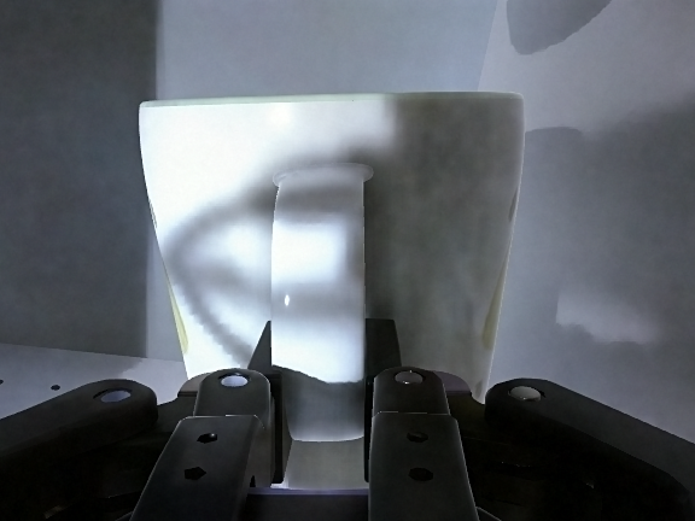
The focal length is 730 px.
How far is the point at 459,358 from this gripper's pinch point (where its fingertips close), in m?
0.036

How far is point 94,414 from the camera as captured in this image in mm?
111

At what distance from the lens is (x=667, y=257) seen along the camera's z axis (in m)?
0.187

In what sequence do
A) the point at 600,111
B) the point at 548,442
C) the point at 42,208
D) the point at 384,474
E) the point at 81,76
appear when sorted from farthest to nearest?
the point at 42,208
the point at 81,76
the point at 600,111
the point at 548,442
the point at 384,474

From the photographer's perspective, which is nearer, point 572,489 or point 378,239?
point 572,489

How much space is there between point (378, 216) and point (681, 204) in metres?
0.080

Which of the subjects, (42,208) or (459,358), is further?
(42,208)

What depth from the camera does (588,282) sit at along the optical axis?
23.3 cm

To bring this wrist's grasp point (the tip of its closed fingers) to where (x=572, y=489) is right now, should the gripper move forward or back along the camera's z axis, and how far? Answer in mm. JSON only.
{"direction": "back", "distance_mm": 50}

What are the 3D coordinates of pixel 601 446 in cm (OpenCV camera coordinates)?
(3.5, 2.6, 10.2)

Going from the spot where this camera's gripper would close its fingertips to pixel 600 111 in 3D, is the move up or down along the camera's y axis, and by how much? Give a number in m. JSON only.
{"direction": "up", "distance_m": 0.072}

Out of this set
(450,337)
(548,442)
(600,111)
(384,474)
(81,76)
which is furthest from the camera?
(81,76)

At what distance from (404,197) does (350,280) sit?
0.121ft

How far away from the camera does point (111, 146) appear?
409mm

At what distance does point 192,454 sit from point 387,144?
3.49 inches

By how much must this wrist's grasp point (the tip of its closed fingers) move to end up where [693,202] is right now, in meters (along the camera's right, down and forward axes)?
(0.089, -0.038, 0.008)

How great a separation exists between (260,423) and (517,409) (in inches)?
1.58

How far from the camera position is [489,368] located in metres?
0.205

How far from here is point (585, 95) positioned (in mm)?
253

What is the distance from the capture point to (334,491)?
0.316ft

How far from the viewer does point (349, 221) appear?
0.136 metres

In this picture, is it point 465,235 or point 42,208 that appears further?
point 42,208

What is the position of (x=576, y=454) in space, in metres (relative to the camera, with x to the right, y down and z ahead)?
(0.033, 0.028, 0.106)

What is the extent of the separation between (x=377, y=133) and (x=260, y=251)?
0.123ft

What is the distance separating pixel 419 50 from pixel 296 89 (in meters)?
0.070

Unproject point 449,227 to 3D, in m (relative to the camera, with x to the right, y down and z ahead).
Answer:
(0.024, -0.008, 0.170)

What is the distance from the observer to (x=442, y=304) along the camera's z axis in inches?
6.93
